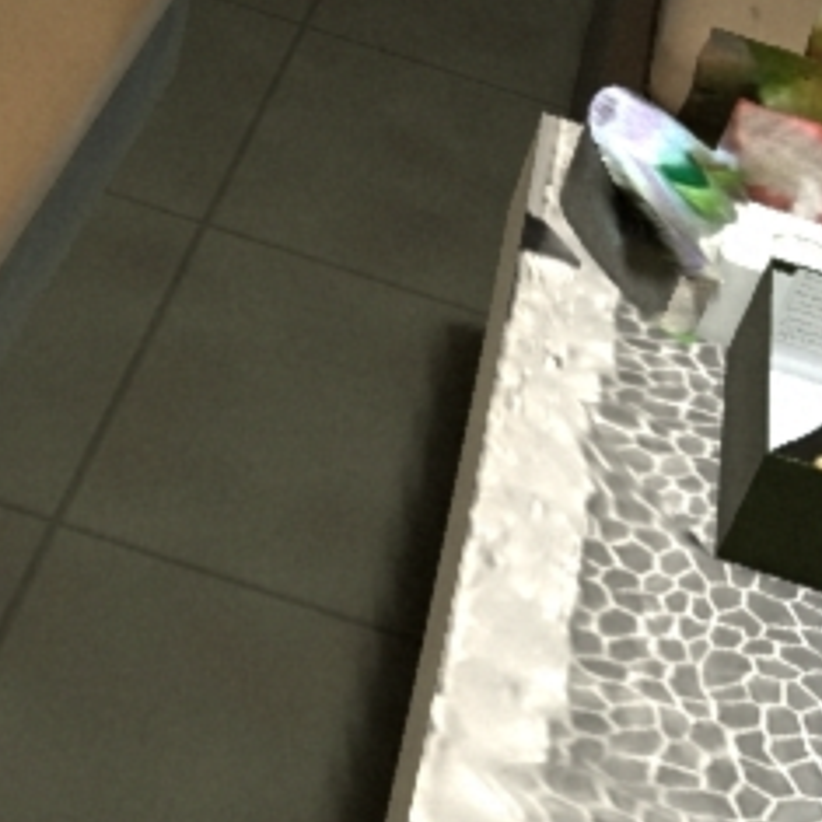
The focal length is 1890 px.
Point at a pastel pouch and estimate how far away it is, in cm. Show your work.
Position in the image: (655, 243)
Edge pixels: (602, 272), (703, 146)
Span in the image = sqrt((703 - 602)^2 + (272 - 146)^2) = 161 px
Real span: about 15.7 cm
Distance from the camera = focal length * real span / span in the image = 1890 * 15.7 / 161 = 184.3 cm
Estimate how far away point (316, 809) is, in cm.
177.7
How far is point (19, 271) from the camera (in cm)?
209.9
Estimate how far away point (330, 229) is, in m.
2.557
